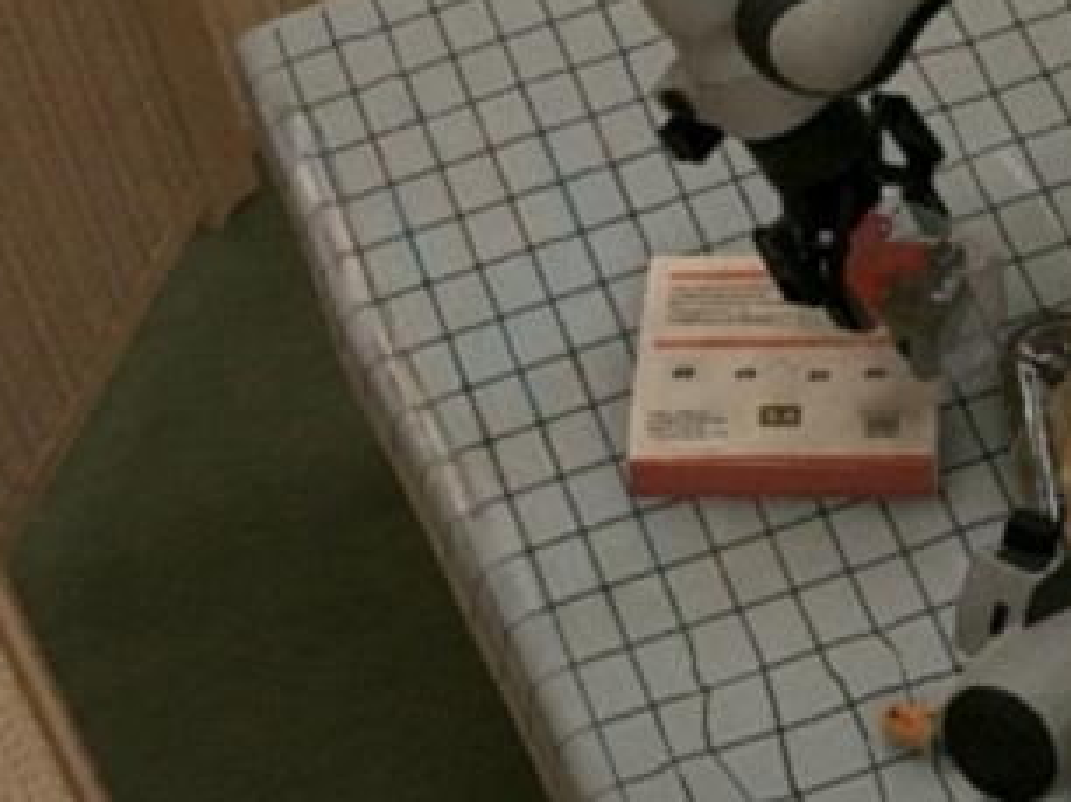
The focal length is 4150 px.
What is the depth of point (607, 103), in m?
2.971
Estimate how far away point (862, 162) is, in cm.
259.2
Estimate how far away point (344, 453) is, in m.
3.743
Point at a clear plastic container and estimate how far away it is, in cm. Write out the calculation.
Pixel: (953, 288)
Edge pixels: (873, 367), (950, 220)
Apparent span = √((950 - 873)² + (367 - 220)²) = 166 px
True span ≈ 10.7 cm
Depth = focal length · true span / apparent span = 4150 · 10.7 / 166 = 267.5 cm
